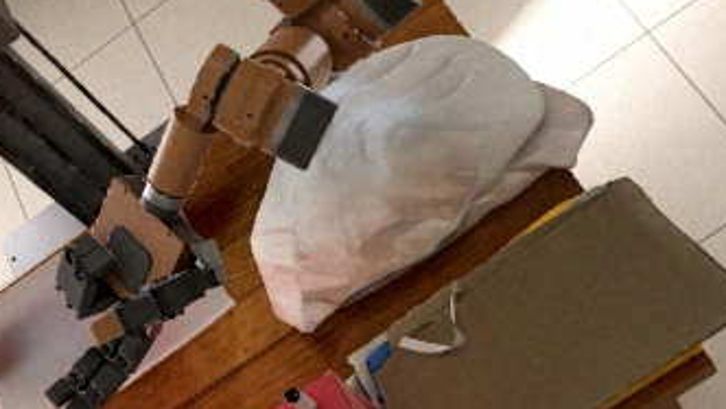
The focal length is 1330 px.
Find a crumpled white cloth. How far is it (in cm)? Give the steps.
Pixel: (357, 224)
Edges: (251, 248), (528, 75)
Span in pixels = sqrt((528 - 251)^2 + (248 - 75)^2) = 327 px
Physical span ≈ 42.5 cm
Distance from the camera = focal length * physical span / span in pixels = 1330 * 42.5 / 327 = 172.9 cm
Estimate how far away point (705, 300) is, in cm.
148.9
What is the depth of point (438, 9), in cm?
187.7
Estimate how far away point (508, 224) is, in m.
1.697
